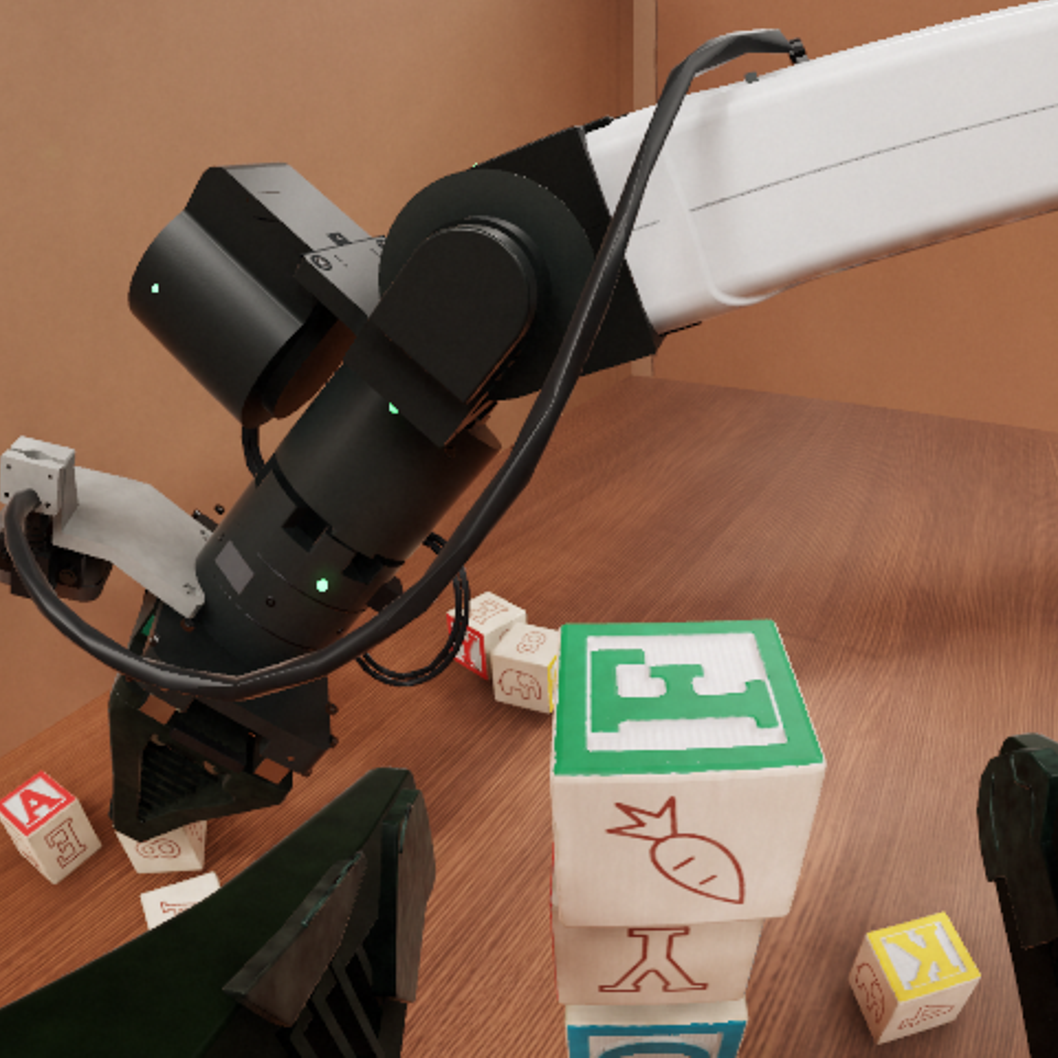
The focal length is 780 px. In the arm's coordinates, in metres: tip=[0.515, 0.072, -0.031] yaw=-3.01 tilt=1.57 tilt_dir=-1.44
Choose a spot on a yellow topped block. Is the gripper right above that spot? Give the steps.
Yellow topped block: at (905, 990)
Going straight down, the gripper lands at: (701, 915)
Error right in the image ~ 0.078 m
Error up in the image ~ 0.052 m, ignoring height (the point only appears below the landing spot because of the viewpoint)
Image right, in the arm's axes = (cos(yaw), sin(yaw)) = (cos(-3.01), sin(-3.01)) = (-0.991, -0.131)
Image up, in the arm's axes = (-sin(yaw), cos(yaw)) = (0.131, -0.991)
Move = error right * image right + error up * image up = 0.078 * (-0.991, -0.131) + 0.052 * (0.131, -0.991) = (-0.070, -0.062) m
Goal = tip + move = (0.515, 0.072) + (-0.070, -0.062) = (0.445, 0.010) m
Distance to move = sqrt((-0.070)**2 + (-0.062)**2) = 0.094 m
Lined up (within 0.02 m)? 0.094 >= 0.02, so no
